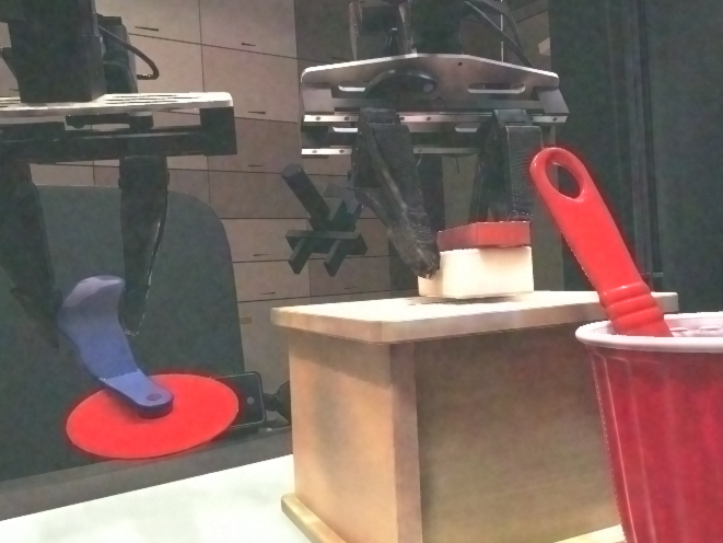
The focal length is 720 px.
[INFO] the point at [467, 108] or the point at [509, 416] in front: The point at [509, 416]
[INFO] the red handled utensil @ [599, 265] or the point at [516, 412] in front: The red handled utensil @ [599, 265]
[INFO] the blue handled utensil @ [164, 424] or the point at [152, 175] in front: The blue handled utensil @ [164, 424]
[INFO] the point at [80, 34] or the point at [648, 351] in front: The point at [648, 351]
